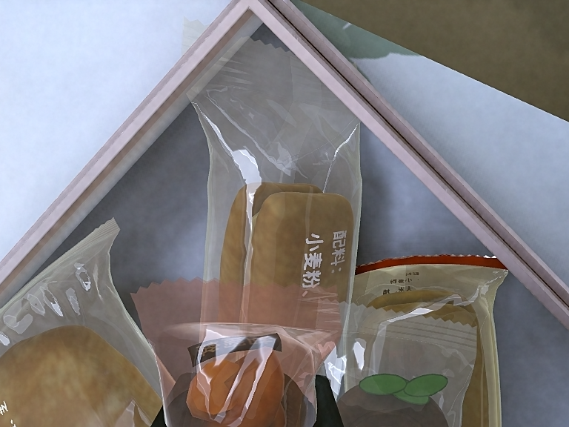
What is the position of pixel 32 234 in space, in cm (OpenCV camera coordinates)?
(-5.3, 0.4, 13.0)

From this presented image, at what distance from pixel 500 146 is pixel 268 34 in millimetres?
77

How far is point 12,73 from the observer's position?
0.19 meters

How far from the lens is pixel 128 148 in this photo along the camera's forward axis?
0.437 ft

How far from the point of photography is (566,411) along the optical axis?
20.9cm

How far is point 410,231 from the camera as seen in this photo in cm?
19.2

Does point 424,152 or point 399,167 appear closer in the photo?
point 424,152

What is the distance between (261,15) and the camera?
0.11 meters

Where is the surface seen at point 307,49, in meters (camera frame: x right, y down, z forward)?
(0.004, -0.031, 0.117)

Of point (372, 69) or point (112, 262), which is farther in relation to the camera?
point (112, 262)

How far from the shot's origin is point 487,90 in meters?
0.18

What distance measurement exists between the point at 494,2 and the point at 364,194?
33.5cm

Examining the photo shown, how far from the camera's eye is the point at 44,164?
0.20 m

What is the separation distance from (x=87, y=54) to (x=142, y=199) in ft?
0.15

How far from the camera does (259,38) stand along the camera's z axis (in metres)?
0.18

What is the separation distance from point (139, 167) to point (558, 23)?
389mm

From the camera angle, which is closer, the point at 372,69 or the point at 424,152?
the point at 424,152
